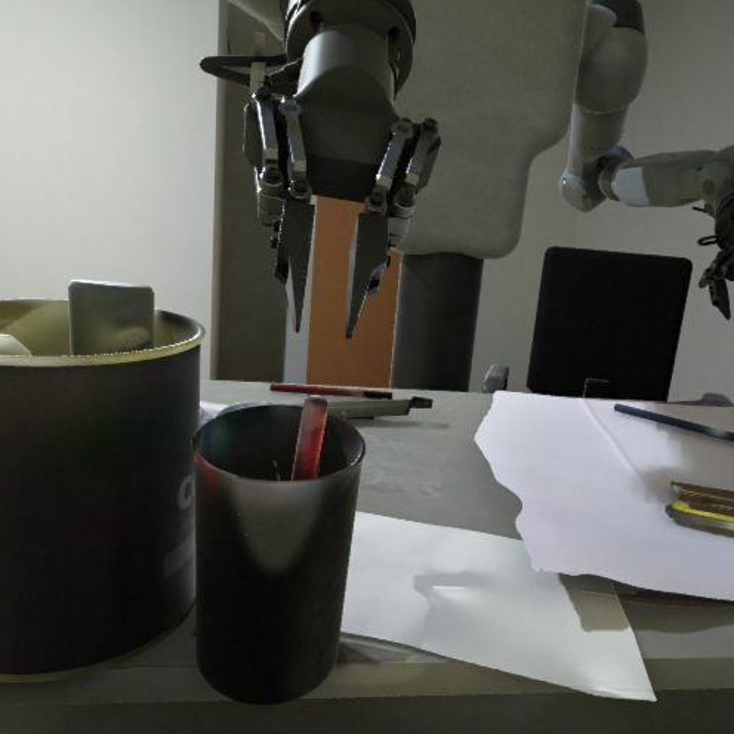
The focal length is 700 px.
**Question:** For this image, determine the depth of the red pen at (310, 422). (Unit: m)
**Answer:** 0.246 metres

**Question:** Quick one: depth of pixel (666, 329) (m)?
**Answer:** 1.987 metres

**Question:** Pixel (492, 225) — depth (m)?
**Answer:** 1.017 metres

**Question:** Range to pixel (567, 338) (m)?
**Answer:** 2.063 metres

